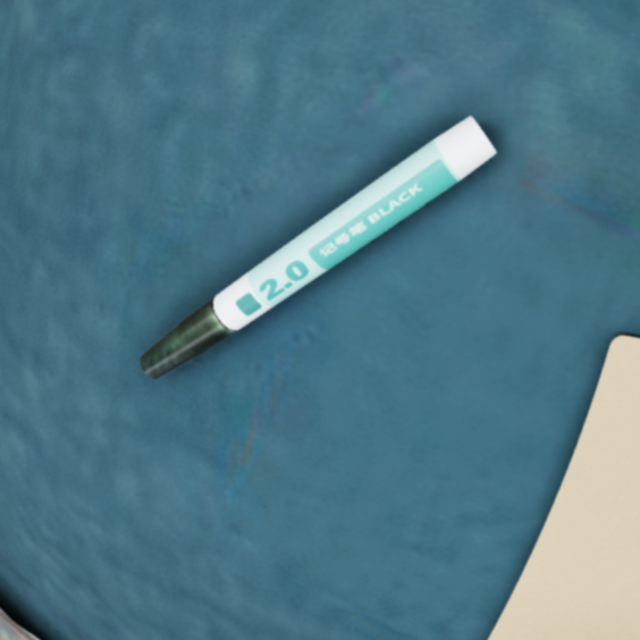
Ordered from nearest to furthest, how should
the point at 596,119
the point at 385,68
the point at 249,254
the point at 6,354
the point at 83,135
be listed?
the point at 596,119 < the point at 385,68 < the point at 249,254 < the point at 83,135 < the point at 6,354

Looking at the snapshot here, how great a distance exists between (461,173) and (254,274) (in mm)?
71

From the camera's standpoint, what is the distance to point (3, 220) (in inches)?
9.12

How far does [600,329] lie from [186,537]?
7.50 inches

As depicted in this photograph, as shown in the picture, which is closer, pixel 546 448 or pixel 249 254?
pixel 546 448

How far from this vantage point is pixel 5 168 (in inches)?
8.87

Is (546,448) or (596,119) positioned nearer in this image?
(596,119)

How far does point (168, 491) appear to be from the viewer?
0.219 meters

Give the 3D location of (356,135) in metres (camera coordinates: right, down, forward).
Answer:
(0.011, -0.058, 0.156)

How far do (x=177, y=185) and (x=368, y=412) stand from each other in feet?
0.350

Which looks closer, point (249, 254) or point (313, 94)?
point (313, 94)

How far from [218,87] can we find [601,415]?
169 millimetres

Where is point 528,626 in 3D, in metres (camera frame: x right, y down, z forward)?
(0.075, 0.119, 0.165)

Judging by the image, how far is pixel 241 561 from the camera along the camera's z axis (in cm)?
21.2

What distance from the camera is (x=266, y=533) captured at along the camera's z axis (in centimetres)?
20.3

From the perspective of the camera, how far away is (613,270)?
0.445 ft

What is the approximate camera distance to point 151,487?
0.732ft

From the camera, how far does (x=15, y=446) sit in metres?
0.265

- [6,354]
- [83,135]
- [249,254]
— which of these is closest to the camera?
[249,254]

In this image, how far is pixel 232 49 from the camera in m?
0.166

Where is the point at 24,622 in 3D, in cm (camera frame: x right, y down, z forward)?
(-23.3, 25.0, 32.7)

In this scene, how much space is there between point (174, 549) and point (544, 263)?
202 millimetres

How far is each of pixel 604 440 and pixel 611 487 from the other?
0.017 metres
